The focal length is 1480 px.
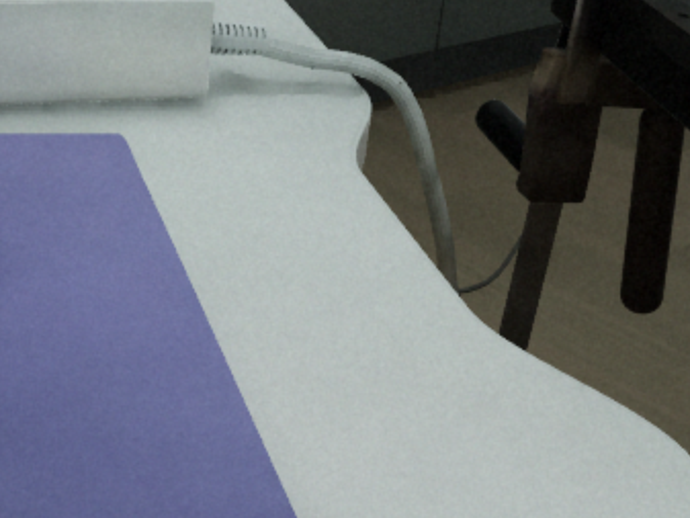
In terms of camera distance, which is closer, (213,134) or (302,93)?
(213,134)

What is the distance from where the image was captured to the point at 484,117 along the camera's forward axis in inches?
35.91

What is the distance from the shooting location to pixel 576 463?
381 millimetres

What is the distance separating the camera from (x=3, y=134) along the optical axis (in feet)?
1.711

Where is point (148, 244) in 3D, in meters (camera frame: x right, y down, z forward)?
(-0.060, -0.004, 0.463)

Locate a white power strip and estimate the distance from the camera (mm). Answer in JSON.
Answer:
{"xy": [7, 25], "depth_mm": 540}

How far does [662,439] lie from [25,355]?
0.171 metres

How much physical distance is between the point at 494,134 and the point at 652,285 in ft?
0.596

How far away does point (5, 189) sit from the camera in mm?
487

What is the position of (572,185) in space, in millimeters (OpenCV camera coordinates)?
(109, -36, 710)

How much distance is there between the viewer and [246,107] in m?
0.585

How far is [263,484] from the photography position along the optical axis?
35.5 centimetres

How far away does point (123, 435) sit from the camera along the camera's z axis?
1.204 feet

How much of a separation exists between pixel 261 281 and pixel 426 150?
196mm

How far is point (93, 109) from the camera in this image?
0.563 m

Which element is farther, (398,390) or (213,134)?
(213,134)

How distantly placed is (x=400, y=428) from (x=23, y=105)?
9.40 inches

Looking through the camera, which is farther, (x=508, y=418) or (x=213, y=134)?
(x=213, y=134)
